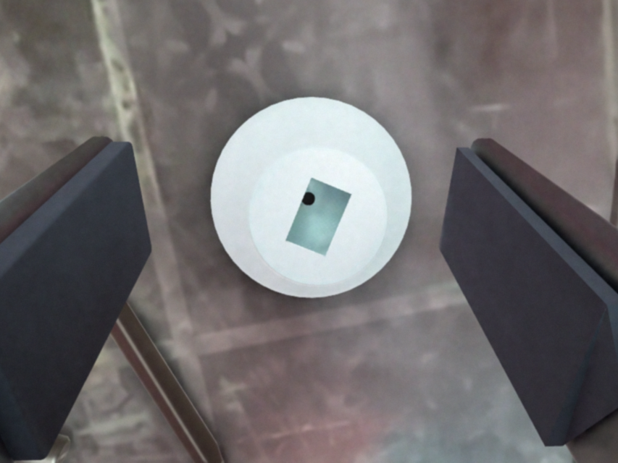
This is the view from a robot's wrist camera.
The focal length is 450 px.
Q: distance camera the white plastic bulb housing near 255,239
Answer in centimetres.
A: It's 9.1 centimetres away.
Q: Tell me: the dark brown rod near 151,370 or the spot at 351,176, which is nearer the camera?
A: the spot at 351,176
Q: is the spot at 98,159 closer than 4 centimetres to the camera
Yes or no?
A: no
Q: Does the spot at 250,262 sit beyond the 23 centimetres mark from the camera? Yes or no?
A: no
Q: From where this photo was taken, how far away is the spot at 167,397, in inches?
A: That's 5.4 inches.
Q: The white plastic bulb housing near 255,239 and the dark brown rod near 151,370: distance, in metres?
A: I'd say 0.071 metres.
